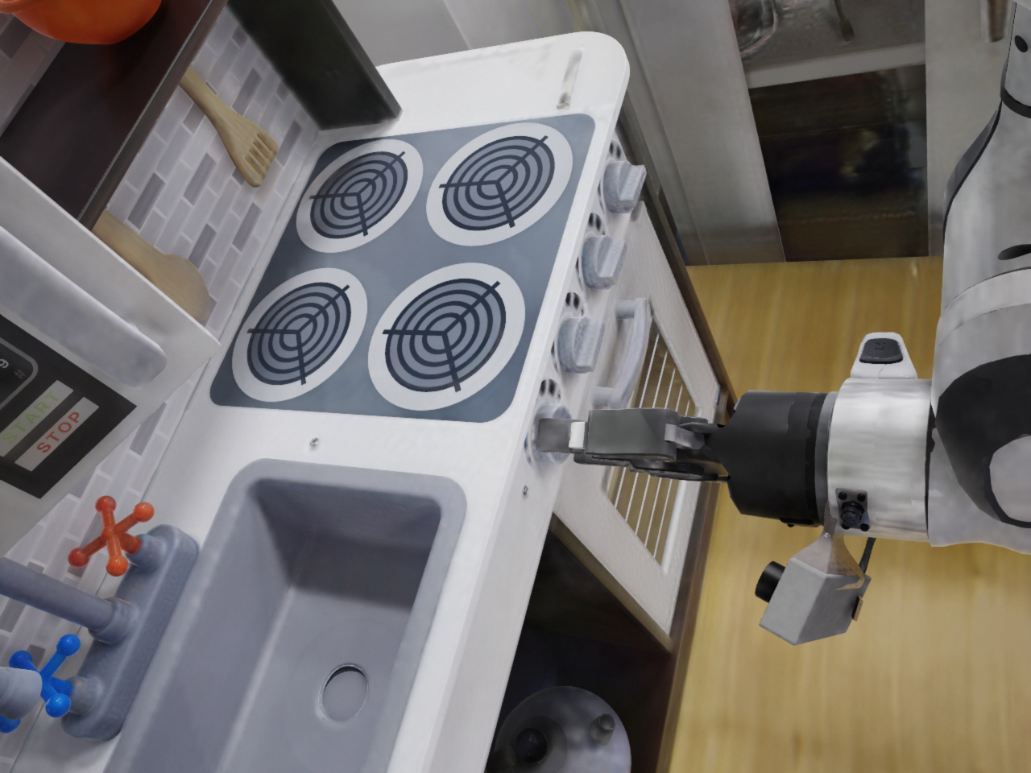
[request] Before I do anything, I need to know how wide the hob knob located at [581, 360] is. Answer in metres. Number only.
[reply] 0.031
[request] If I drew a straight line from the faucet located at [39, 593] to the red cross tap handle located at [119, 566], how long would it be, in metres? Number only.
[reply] 0.043
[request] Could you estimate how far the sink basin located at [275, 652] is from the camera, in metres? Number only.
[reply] 0.592
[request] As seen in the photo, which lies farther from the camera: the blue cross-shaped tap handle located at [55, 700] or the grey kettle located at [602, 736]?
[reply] grey kettle
